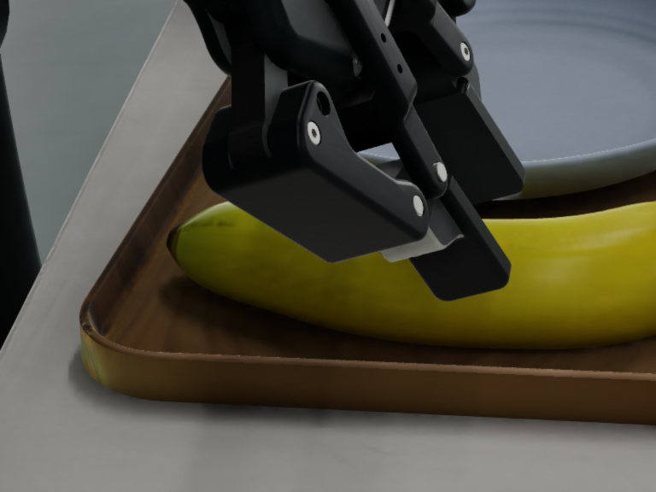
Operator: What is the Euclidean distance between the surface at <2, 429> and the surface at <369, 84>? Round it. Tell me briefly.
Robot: The distance is about 20 centimeters.
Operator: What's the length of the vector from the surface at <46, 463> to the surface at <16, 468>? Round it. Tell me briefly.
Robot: Estimated: 1 centimeter.
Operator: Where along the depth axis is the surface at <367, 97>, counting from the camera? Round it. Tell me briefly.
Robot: Roughly 55 centimeters.
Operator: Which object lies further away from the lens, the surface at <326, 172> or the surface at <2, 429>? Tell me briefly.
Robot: My answer is the surface at <2, 429>.
